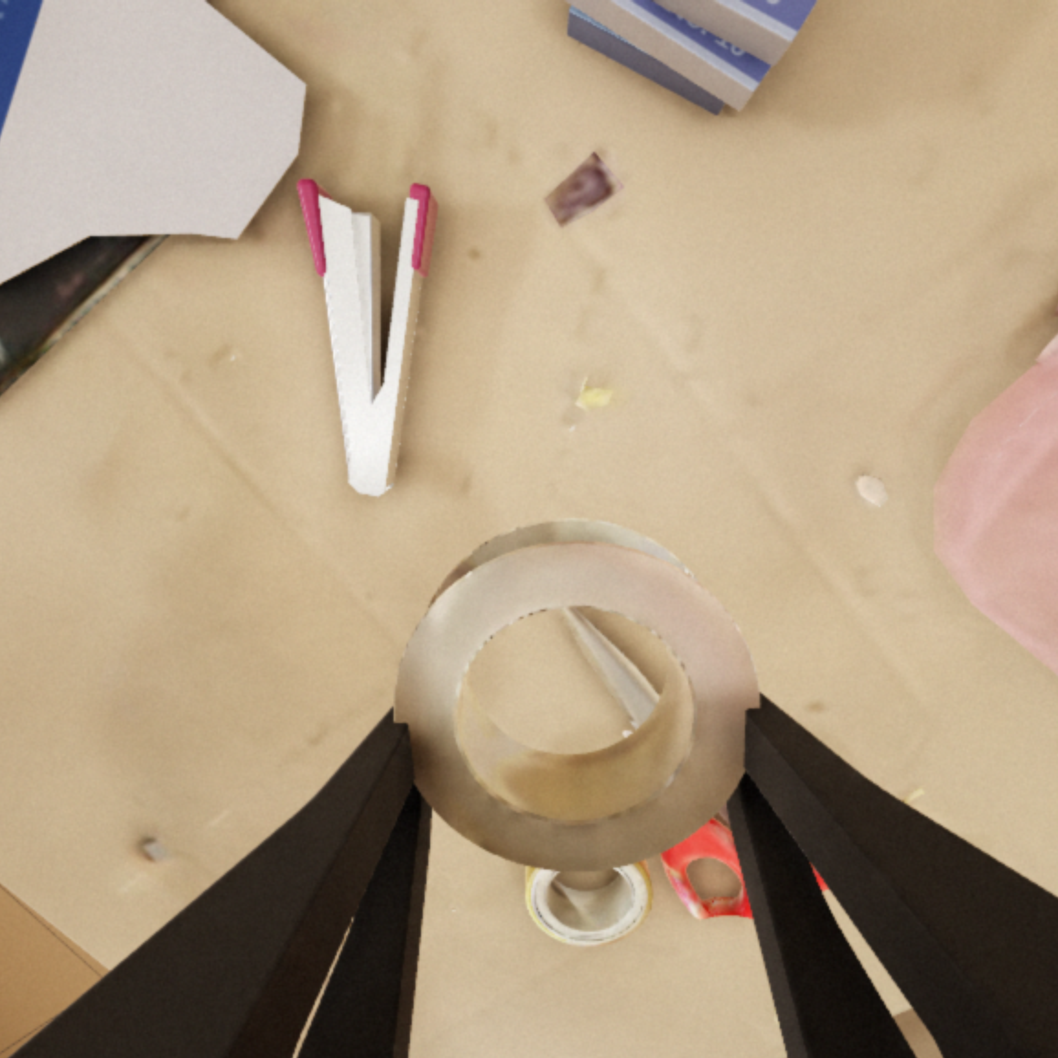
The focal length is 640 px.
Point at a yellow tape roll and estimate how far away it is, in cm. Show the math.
Position in the image: (623, 905)
Opposite edges: (527, 907), (653, 901)
Apparent size = √((653 - 527)² + (907 - 901)²) = 126 px
Real size ≈ 5.1 cm
Depth = focal length · real size / apparent size = 640 · 5.1 / 126 = 25.9 cm
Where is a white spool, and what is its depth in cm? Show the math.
Position in the image: (610, 819)
Opposite edges: (446, 575), (700, 829)
Apparent size = √((700 - 446)² + (829 - 575)²) = 359 px
Real size ≈ 5.5 cm
Depth = focal length · real size / apparent size = 640 · 5.5 / 359 = 9.8 cm
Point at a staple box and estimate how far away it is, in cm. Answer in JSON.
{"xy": [698, 55], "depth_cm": 17.5}
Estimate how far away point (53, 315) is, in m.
0.225
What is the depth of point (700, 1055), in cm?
30.9
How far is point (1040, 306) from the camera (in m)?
0.211
